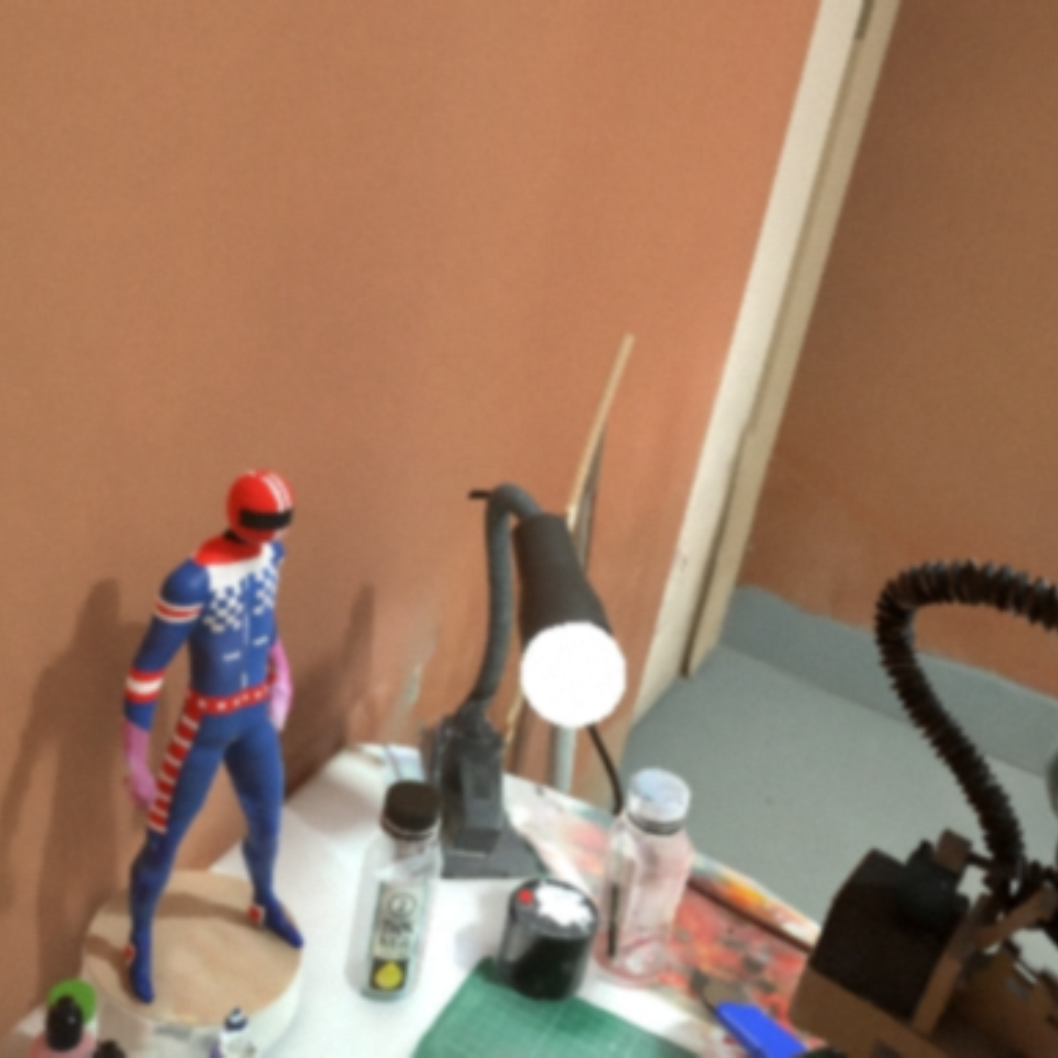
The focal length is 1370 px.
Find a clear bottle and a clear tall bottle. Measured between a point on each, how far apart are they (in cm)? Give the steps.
Clear bottle: pixel (643, 940), depth ≈ 90.6 cm
Clear tall bottle: pixel (389, 976), depth ≈ 85.6 cm
Offset across the image ≈ 16.5 cm
Depth offset = 90.6 - 85.6 = 5.0 cm
Distance = sqrt(offset across the image^2 + depth offset^2) = sqrt(16.5^2 + 5.0^2) = 17.2 cm
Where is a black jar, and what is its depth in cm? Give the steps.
Position in the image: (538, 932)
Opposite edges: (531, 999), (561, 882)
Span in the image = sqrt((561 - 531)^2 + (999 - 882)^2) = 121 px
Physical span ≈ 7.8 cm
Depth = focal length * physical span / span in the image = 1370 * 7.8 / 121 = 88.3 cm
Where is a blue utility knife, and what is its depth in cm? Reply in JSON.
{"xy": [737, 1015], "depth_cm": 89.7}
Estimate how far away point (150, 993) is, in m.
0.78
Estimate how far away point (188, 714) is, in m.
0.73
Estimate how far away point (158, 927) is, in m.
0.84
